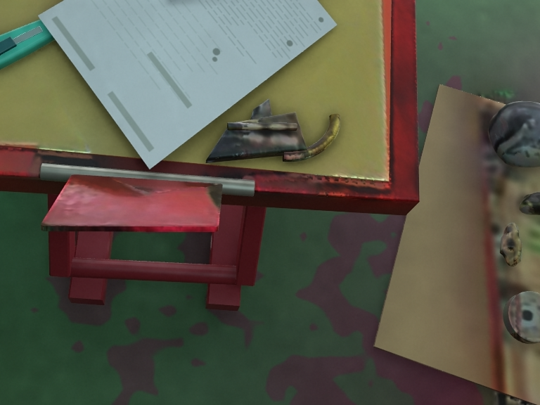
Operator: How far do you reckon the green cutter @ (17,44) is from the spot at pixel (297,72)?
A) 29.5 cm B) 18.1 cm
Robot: A)
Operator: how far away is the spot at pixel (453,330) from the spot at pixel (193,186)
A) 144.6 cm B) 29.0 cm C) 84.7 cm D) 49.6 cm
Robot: C)
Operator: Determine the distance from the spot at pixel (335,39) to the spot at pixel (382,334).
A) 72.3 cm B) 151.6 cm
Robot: A)
